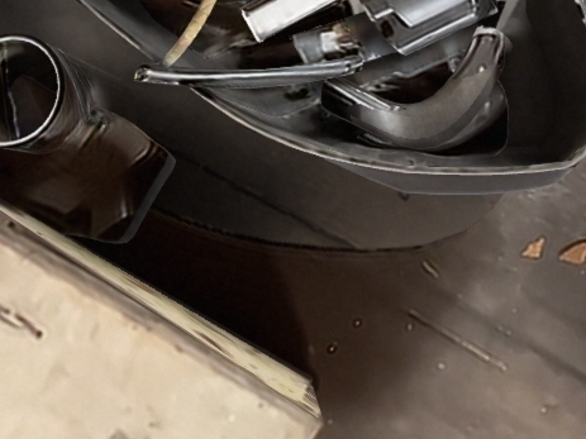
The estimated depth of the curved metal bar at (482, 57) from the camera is 569 millimeters.
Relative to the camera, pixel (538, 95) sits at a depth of 630 millimeters.
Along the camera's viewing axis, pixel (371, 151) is 574 millimeters out.
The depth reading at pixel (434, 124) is 563 millimeters.
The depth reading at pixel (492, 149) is 581 millimeters.
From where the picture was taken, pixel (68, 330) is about 545 millimeters away.
